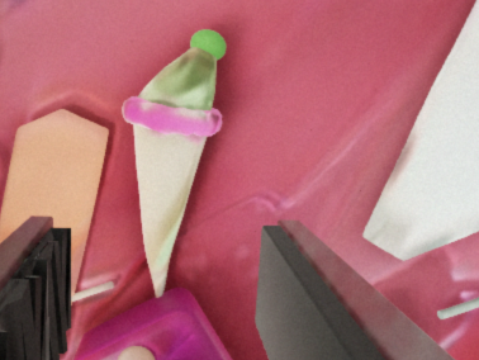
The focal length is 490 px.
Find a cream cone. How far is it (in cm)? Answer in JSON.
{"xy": [181, 99], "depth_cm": 18.7}
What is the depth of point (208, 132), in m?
0.191
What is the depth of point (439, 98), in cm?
19.9
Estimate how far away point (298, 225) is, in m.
0.083
